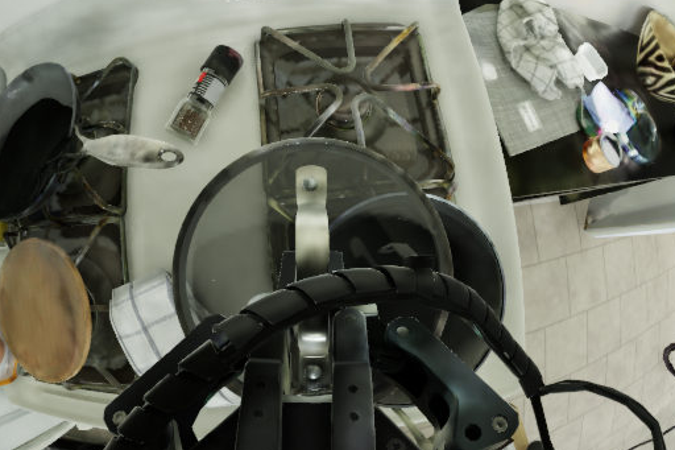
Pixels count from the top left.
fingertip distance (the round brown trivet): 0.353 m
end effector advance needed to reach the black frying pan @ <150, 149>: 0.113 m
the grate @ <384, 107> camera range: 0.339 m
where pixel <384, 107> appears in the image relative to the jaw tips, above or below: above
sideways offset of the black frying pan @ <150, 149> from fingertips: 0.137 m left
